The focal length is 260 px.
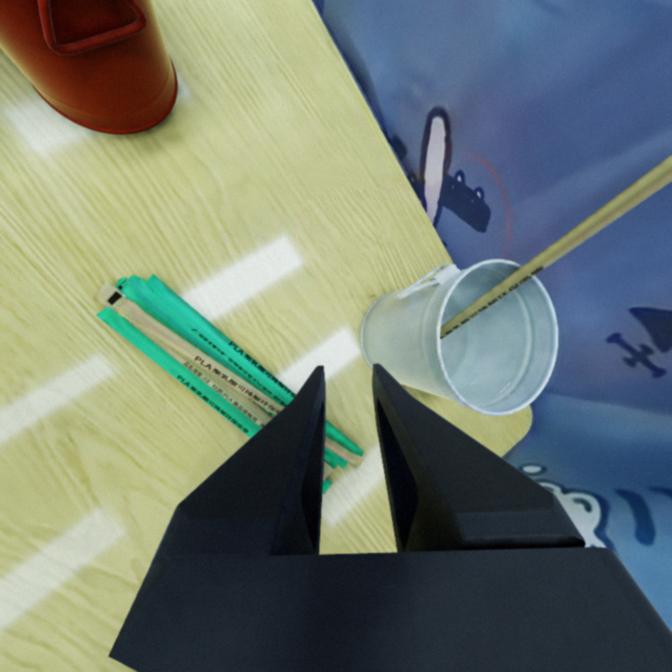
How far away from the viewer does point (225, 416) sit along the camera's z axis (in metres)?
0.22

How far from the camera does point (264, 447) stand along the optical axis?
0.197ft

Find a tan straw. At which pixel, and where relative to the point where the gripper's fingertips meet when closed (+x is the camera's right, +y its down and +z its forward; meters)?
(262,401), offset (-0.067, 0.037, 0.103)

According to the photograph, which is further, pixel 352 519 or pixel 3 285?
pixel 352 519

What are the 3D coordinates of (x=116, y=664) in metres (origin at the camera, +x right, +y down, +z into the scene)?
(-0.168, 0.251, 0.201)

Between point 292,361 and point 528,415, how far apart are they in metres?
0.30

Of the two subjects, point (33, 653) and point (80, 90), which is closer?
point (80, 90)

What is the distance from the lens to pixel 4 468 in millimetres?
182

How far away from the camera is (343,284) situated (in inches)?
10.01

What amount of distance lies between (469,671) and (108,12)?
0.884 ft

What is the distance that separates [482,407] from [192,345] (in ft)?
0.71

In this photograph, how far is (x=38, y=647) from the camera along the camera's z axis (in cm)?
18.7

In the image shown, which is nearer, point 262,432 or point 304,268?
point 262,432

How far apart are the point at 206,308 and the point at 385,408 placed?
7.32 inches

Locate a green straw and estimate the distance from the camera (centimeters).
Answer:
(128,292), 19.8 centimeters

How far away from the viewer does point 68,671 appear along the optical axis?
192 millimetres

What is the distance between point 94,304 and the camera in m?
0.20

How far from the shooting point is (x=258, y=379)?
226mm

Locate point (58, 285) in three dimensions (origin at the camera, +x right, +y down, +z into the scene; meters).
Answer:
(-0.201, -0.036, 0.190)
